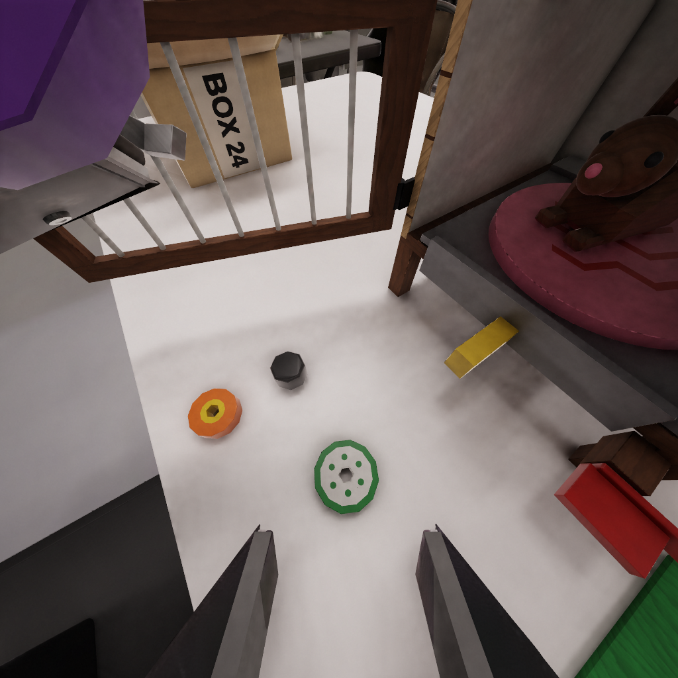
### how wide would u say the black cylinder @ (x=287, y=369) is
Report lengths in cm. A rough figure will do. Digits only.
2

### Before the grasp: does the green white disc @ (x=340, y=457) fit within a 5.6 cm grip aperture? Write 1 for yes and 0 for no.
1

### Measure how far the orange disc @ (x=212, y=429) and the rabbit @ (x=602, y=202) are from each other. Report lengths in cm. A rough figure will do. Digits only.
25

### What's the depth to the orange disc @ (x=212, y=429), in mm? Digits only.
150

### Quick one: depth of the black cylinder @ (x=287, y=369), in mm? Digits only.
161

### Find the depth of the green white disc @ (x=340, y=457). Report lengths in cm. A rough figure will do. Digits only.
14

